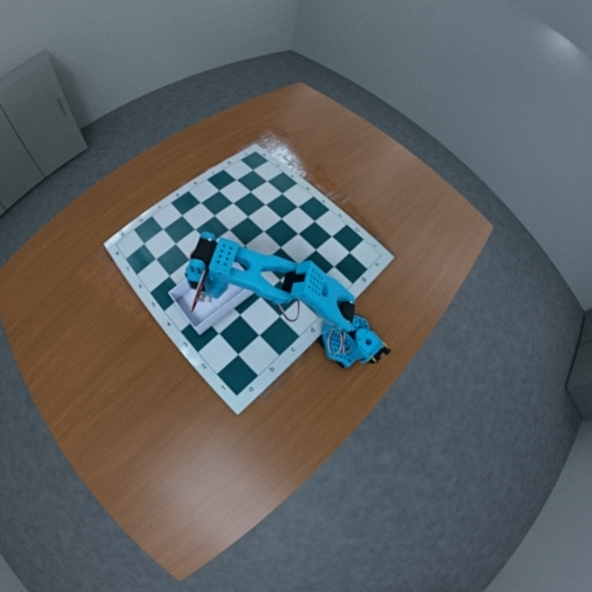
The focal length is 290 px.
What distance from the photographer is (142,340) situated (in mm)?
529

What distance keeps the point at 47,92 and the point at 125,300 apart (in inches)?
70.06

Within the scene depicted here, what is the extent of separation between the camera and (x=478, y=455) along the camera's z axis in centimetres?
120.7

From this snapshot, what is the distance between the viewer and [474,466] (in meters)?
1.183

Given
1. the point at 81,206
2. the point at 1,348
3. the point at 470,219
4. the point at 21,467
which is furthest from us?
the point at 1,348

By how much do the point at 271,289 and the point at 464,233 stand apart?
67.8 cm

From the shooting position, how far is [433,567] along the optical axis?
0.942 metres

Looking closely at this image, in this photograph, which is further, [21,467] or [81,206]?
[21,467]

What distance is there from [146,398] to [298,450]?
0.311 m

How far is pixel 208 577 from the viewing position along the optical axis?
840 mm

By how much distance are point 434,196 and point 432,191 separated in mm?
23

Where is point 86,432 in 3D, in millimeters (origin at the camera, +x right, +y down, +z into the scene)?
(-431, 282, 439)

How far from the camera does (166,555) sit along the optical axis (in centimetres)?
37.1

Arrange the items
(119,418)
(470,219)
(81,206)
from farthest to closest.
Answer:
(470,219) → (81,206) → (119,418)

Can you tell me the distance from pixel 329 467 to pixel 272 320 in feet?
3.037

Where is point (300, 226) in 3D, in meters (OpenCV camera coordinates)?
(0.012, -0.164, 0.672)

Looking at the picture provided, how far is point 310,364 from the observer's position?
1.840 ft

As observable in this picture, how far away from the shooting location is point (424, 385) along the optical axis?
52.08 inches

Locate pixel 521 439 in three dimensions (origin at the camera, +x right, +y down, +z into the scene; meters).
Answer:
(1.417, 0.901, 1.260)

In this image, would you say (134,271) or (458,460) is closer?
(134,271)

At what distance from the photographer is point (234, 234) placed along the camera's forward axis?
641mm

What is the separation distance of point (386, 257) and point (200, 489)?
652 millimetres

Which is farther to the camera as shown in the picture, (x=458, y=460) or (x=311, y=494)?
(x=458, y=460)
